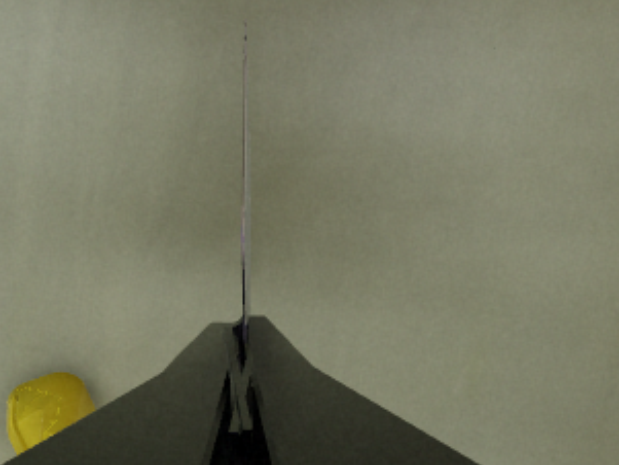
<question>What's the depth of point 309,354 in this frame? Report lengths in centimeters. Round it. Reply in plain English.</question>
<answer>Roughly 42 cm.</answer>
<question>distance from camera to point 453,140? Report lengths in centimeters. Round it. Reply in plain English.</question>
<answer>Depth: 40 cm.</answer>
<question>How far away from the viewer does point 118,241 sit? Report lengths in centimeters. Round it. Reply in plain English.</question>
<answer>The depth is 41 cm.</answer>
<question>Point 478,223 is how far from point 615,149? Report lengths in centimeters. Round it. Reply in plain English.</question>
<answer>~5 cm</answer>
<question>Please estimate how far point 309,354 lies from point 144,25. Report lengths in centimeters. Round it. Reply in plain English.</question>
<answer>Close to 12 cm.</answer>
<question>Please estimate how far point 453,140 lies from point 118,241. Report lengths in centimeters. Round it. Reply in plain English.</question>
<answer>It's about 10 cm.</answer>
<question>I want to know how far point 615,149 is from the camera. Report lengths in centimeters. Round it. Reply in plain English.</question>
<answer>Around 40 cm.</answer>
